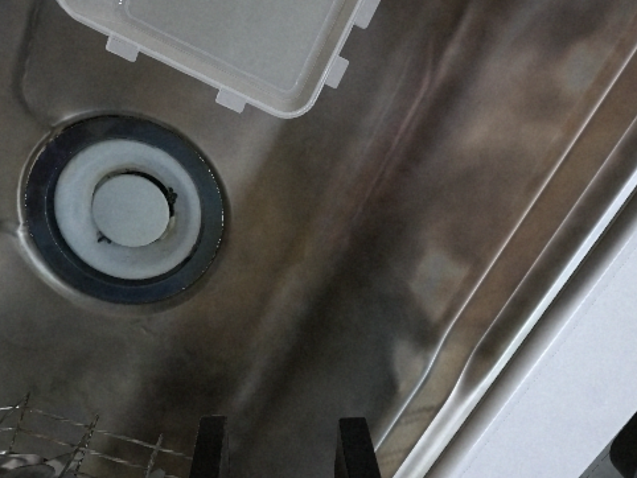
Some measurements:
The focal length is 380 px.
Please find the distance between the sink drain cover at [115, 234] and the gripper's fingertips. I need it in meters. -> 0.317
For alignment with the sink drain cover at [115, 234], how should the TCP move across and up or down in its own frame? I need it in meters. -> left by 0.162, then down by 0.059
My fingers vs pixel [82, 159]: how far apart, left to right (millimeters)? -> left by 186
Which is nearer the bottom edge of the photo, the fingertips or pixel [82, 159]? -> the fingertips
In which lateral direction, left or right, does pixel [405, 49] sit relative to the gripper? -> right
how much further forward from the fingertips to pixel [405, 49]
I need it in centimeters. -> 24.3
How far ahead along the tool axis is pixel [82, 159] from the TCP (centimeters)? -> 27.1
